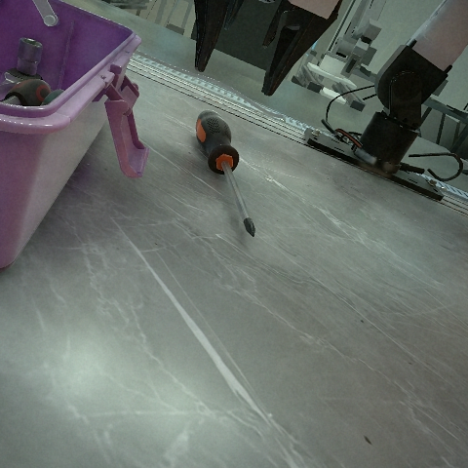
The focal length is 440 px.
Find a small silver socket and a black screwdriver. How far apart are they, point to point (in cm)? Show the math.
Small silver socket: at (27, 65), depth ≈ 34.1 cm
Black screwdriver: at (219, 152), depth ≈ 35.8 cm
Difference in the image plane ≈ 16.3 cm
Depth difference = 35.8 - 34.1 = 1.7 cm
Total distance = √(difference in the image plane² + depth difference²) = √(16.3² + 1.7²) = 16.4 cm
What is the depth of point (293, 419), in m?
0.171
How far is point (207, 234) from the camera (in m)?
0.274
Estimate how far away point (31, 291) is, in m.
0.178
